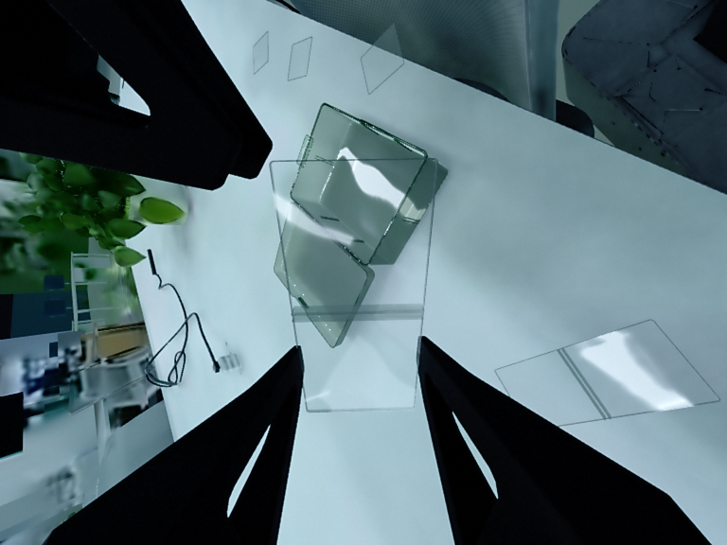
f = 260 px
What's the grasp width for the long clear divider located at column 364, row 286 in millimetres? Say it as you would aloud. fifty-one millimetres
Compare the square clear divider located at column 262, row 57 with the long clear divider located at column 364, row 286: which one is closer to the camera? the long clear divider
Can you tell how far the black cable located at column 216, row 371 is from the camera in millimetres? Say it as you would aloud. five hundred nineteen millimetres
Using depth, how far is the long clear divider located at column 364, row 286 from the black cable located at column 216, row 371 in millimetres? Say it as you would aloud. five hundred fifty-two millimetres
